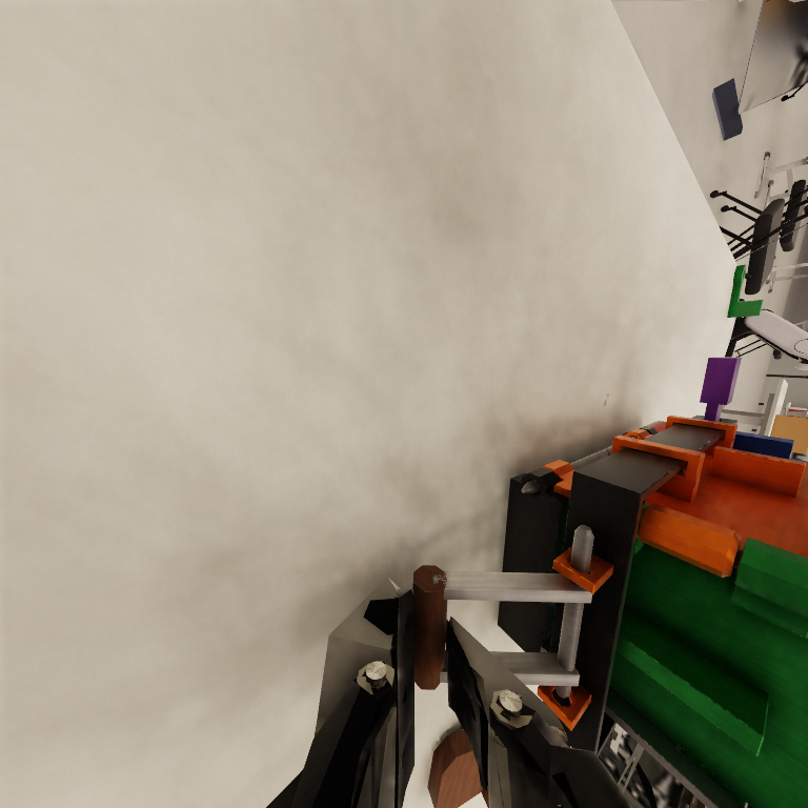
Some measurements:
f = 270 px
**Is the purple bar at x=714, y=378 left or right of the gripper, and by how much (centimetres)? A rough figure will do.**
right 22 centimetres

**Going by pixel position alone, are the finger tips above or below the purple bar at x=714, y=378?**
below

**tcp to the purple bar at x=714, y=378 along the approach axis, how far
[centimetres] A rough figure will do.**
approximately 8 centimetres

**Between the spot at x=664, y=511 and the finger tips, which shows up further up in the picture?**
the spot at x=664, y=511

